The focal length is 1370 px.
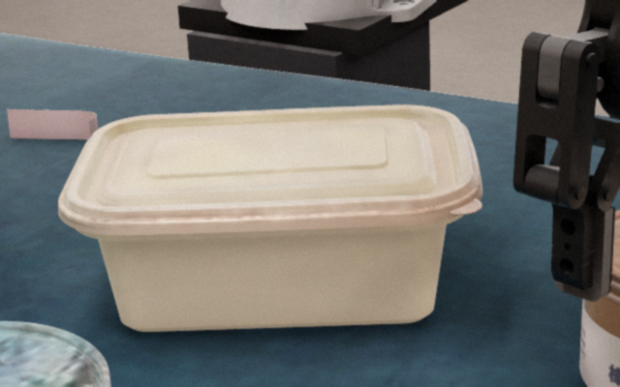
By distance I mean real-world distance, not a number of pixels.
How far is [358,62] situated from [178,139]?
0.41m

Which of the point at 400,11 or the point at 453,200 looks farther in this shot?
the point at 400,11

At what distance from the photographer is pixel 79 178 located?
610mm

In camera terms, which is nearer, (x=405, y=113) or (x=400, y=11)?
(x=405, y=113)

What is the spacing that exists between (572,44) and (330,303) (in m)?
0.19

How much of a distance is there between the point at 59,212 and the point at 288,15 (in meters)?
0.46

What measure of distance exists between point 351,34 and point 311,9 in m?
0.04

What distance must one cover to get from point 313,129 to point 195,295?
0.10 metres

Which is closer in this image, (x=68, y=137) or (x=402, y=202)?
(x=402, y=202)

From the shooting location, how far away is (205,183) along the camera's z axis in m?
0.60

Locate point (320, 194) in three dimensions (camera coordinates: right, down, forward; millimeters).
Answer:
(4, 1, 587)

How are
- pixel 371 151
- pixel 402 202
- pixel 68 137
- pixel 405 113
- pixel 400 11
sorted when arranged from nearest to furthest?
pixel 402 202
pixel 371 151
pixel 405 113
pixel 68 137
pixel 400 11

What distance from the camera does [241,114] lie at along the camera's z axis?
68.0 cm

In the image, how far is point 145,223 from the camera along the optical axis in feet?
1.87

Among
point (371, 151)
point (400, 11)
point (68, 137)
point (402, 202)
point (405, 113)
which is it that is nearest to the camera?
point (402, 202)

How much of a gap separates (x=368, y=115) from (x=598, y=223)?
198mm

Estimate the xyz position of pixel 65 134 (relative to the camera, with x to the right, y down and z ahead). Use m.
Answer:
(-0.154, -0.037, 0.858)

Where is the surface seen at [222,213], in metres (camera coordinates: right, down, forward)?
(-0.037, 0.008, 0.570)

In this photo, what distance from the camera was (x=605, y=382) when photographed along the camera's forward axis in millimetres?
530

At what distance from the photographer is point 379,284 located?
23.65 inches

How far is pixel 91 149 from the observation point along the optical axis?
25.31 inches

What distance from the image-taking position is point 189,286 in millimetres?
602

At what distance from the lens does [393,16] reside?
1031mm
